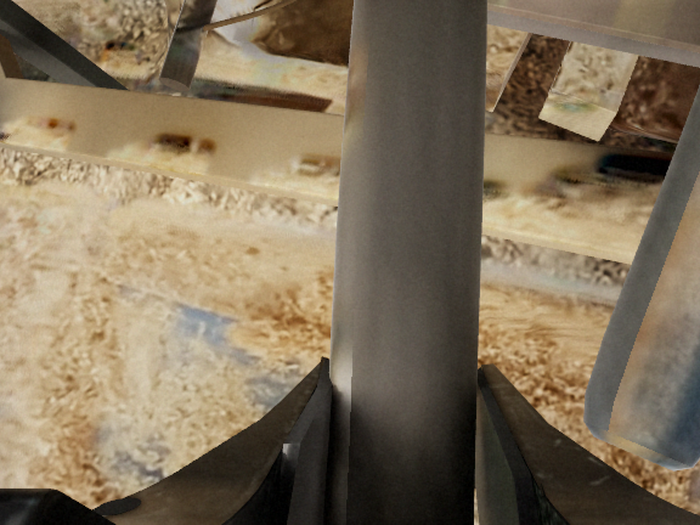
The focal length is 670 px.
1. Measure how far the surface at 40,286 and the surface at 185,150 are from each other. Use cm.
About 60.6 cm.
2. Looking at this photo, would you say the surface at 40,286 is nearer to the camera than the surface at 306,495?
No.
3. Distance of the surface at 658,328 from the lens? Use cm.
About 16.7 cm.
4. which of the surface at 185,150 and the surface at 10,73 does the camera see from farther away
The surface at 10,73.
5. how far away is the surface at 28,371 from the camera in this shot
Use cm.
About 101.1 cm.
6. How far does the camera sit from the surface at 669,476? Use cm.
About 84.1 cm.
